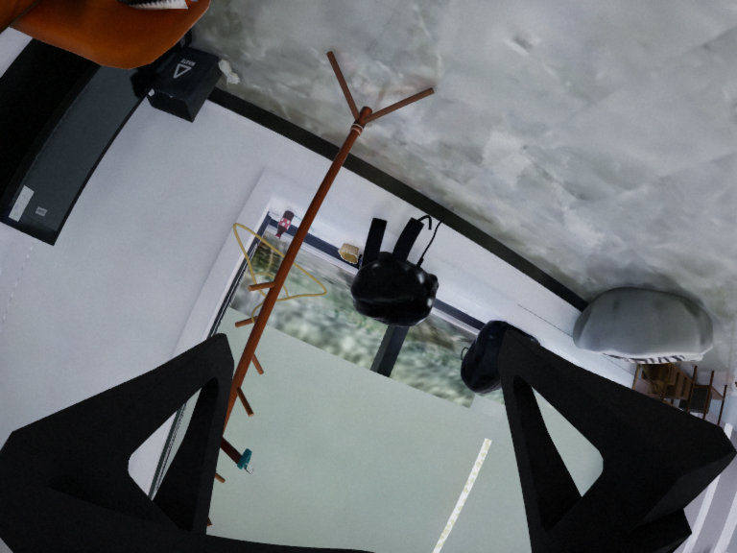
From the camera, how far is the black backpack near [398, 286]?
Options: 266.3 cm | 165.3 cm | 102.6 cm | 429.0 cm
=> 165.3 cm
Which is further off, the grey bean bag chair near [647, 340] or the spot at pixel [455, 117]?
Options: the spot at pixel [455, 117] | the grey bean bag chair near [647, 340]
=> the grey bean bag chair near [647, 340]
What distance is the brown wooden coat stand near [295, 247] from the camera at?
Options: 236.5 cm | 50.6 cm | 23.4 cm | 109.4 cm
=> 109.4 cm
Between the spot at pixel [193, 369] and the spot at pixel [338, 89], which is at greater depth?
Options: the spot at pixel [193, 369] | the spot at pixel [338, 89]
=> the spot at pixel [338, 89]
Can you estimate how far the black backpack near [398, 286] is from the grey bean bag chair near [647, 340]?
Options: 225.5 cm | 130.8 cm | 388.7 cm | 75.9 cm
=> 130.8 cm
